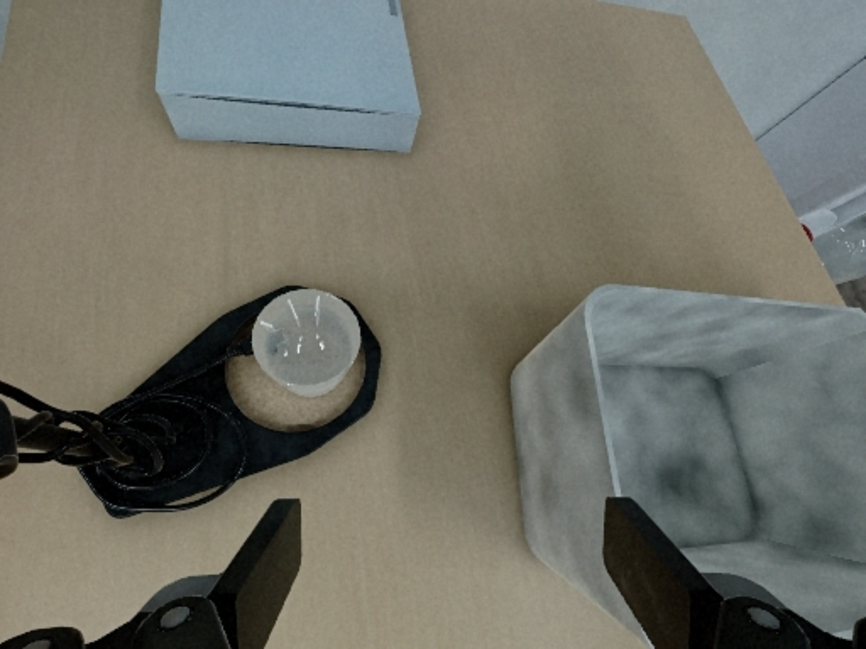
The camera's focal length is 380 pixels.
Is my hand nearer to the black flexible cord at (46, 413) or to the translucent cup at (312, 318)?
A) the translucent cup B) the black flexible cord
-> B
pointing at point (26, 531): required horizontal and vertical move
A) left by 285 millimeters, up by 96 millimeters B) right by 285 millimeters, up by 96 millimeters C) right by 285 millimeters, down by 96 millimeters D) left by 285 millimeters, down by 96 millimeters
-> D
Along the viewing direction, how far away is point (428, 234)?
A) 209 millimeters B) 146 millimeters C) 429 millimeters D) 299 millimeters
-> C
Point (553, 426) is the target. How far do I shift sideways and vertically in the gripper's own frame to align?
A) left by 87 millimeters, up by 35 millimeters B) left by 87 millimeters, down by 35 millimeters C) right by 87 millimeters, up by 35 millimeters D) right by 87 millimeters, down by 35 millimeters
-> D
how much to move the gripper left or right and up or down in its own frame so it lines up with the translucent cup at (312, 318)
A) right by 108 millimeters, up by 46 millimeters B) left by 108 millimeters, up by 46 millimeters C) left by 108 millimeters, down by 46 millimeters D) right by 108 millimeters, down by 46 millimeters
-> B
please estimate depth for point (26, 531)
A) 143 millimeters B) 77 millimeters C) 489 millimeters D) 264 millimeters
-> D
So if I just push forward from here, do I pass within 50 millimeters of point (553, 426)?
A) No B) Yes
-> A
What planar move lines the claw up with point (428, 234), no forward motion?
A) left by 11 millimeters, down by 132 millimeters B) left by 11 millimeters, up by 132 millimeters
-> B
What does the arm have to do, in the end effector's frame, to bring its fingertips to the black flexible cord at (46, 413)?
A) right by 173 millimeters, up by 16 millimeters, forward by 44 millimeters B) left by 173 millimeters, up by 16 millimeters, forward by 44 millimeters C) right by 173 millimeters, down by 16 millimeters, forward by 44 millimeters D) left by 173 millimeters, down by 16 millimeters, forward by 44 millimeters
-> B
